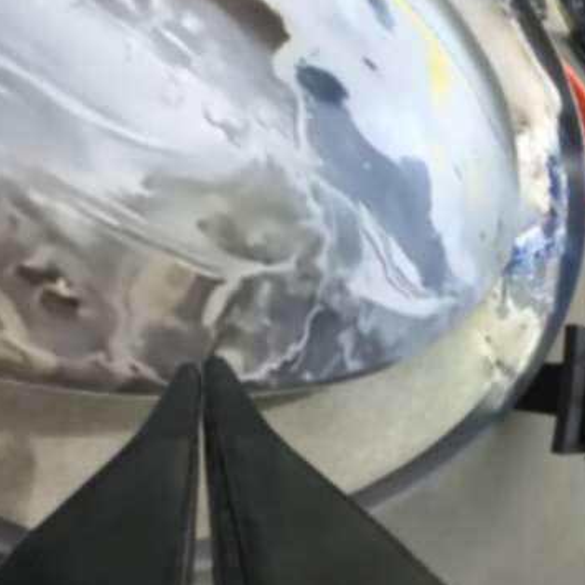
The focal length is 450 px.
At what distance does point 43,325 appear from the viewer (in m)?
0.09

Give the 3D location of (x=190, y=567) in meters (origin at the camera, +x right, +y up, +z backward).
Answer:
(-0.016, -0.049, -0.068)

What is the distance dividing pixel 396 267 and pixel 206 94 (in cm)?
9.4

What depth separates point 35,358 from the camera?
3.78 inches

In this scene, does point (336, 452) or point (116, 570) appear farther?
point (336, 452)

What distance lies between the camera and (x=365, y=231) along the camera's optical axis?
148 mm

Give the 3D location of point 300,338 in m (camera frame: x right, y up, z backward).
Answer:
(0.003, -0.015, -0.142)

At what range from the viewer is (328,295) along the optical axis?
0.14 meters

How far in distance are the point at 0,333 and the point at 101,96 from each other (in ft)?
0.20

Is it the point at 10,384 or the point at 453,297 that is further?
the point at 453,297

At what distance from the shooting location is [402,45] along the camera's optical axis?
0.529ft

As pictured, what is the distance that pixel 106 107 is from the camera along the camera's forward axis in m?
0.09

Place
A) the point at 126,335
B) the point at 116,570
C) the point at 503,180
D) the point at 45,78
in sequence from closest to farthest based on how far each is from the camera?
the point at 116,570
the point at 45,78
the point at 126,335
the point at 503,180

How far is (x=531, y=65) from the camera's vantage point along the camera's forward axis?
315mm

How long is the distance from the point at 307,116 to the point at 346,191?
0.03 meters

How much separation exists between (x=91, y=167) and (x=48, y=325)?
39mm

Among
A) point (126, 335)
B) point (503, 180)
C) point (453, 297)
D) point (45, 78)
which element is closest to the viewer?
point (45, 78)

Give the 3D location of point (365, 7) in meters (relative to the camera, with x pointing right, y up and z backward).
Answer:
(0.033, 0.108, -0.148)

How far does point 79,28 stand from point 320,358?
0.12 meters

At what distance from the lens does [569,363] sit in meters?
0.29

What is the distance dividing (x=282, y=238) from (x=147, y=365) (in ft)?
0.17

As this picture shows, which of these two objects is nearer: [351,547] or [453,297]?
[351,547]

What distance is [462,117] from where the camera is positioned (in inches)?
7.95
